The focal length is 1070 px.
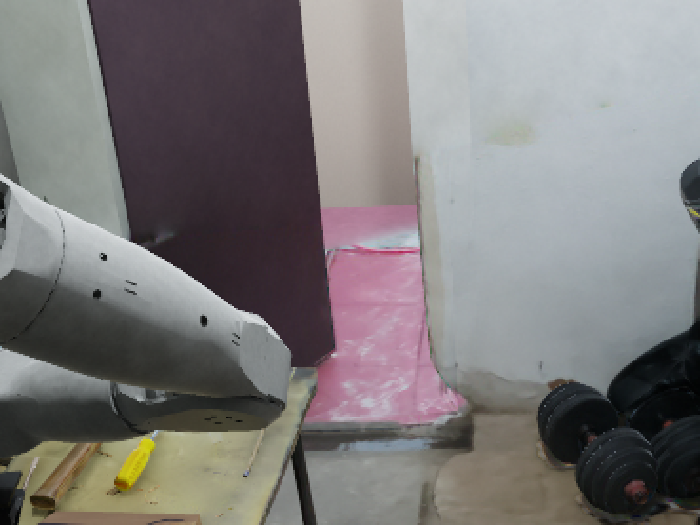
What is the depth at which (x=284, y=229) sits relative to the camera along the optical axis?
3282 millimetres

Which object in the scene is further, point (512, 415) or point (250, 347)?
point (512, 415)

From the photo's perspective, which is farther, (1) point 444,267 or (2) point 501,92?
(1) point 444,267

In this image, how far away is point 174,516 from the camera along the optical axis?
1.413 m

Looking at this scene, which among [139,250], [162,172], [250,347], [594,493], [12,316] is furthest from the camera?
[162,172]

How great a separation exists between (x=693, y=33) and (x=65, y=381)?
5.804ft

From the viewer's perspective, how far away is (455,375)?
2822 millimetres

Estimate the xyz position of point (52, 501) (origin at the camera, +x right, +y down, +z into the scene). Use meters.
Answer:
(-0.403, 0.324, 1.453)

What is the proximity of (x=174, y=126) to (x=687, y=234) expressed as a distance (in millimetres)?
1333

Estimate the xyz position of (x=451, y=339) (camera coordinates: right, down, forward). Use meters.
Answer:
(0.264, 0.200, 2.776)

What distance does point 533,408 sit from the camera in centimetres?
283.5

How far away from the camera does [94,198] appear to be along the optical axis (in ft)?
8.883

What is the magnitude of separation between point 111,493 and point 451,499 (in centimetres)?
122.6

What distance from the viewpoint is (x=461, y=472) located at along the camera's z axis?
2639 mm

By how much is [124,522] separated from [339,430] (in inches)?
59.03

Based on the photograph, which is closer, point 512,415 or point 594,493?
point 594,493

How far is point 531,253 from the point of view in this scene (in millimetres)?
2647

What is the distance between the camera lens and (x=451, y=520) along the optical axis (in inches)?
97.54

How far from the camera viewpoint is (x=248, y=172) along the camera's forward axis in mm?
3101

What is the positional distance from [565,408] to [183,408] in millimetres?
1678

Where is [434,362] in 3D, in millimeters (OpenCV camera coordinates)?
(222, 262, 2812)

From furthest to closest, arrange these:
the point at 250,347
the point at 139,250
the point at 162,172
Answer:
the point at 162,172
the point at 250,347
the point at 139,250

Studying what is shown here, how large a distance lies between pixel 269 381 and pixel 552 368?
1890 millimetres
